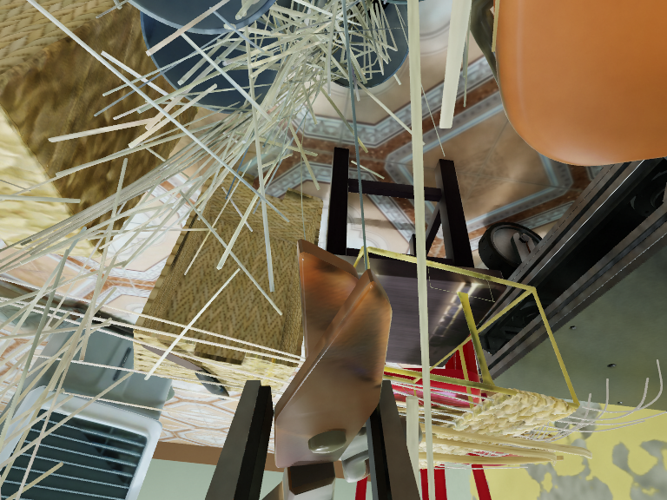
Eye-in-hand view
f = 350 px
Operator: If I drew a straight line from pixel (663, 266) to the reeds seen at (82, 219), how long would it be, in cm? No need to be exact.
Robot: 54cm.
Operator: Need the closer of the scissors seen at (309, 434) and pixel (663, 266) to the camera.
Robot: The scissors seen at (309, 434).
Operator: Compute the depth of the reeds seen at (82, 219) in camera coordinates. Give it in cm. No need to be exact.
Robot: 23cm.
